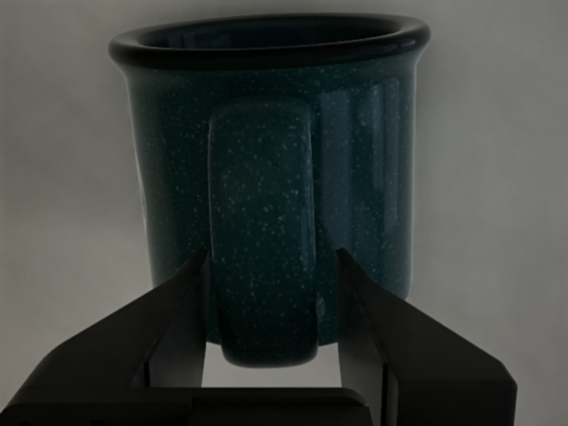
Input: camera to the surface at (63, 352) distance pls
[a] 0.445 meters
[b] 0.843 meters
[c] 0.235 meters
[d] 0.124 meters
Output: [d]
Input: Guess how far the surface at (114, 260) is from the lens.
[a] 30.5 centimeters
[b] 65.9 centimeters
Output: [a]
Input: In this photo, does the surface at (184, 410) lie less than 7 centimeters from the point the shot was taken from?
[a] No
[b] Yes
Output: [a]
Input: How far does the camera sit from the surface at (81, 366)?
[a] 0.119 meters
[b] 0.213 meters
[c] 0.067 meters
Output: [a]
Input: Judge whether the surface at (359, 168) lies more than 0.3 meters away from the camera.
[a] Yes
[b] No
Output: [b]
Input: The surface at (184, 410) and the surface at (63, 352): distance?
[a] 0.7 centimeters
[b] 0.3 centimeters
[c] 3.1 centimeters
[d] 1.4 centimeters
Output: [c]
